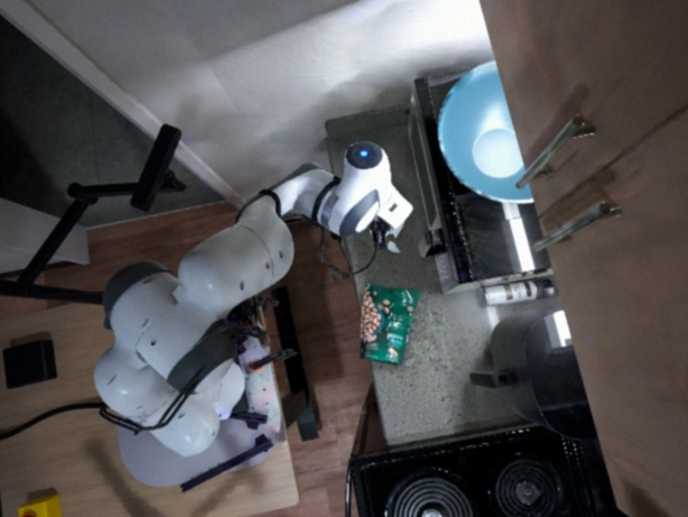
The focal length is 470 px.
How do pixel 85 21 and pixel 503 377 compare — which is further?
pixel 503 377

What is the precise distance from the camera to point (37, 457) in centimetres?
132.2

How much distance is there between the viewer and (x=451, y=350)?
124.0 cm

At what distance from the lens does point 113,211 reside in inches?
91.00

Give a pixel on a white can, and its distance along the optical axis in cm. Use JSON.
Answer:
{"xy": [507, 292], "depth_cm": 120.0}

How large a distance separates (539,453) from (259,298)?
0.819 meters

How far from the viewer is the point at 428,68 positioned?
1.103m

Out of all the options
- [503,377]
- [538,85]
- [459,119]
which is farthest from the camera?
[503,377]

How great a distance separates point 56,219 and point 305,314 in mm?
1190

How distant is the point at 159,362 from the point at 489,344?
874 mm

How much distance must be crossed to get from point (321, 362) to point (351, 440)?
14.13 inches

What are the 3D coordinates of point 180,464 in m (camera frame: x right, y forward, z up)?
(-0.446, 1.282, -0.565)

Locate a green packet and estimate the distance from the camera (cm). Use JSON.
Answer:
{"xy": [399, 307], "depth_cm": 126.2}

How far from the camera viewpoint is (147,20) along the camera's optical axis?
79.1 cm

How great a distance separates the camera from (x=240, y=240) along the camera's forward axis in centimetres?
67.3

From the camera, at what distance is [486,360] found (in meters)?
1.229

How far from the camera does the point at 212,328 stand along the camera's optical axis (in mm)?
647

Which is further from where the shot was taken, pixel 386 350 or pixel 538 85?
pixel 386 350

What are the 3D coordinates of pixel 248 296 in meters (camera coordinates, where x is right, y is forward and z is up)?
(-0.141, 0.691, -0.056)
